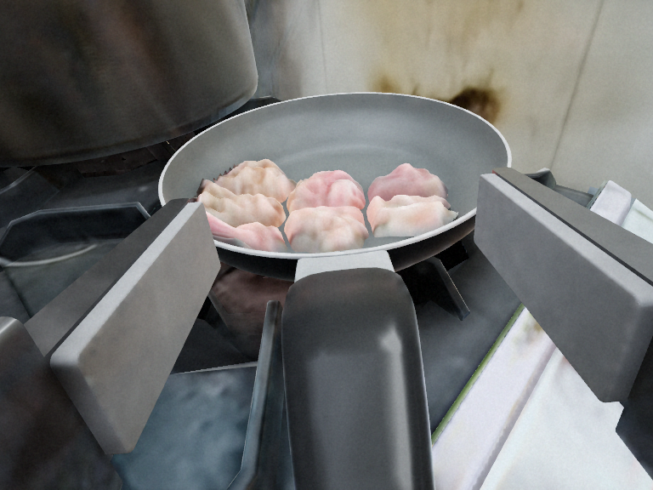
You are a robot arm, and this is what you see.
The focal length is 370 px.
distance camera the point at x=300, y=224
19.2 centimeters
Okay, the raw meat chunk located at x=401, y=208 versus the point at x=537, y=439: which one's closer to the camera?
the point at x=537, y=439
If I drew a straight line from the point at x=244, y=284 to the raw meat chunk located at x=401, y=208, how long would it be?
10.6 centimeters
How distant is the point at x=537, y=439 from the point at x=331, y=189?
15.4 centimeters
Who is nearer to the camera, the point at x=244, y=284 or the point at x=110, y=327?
the point at x=110, y=327
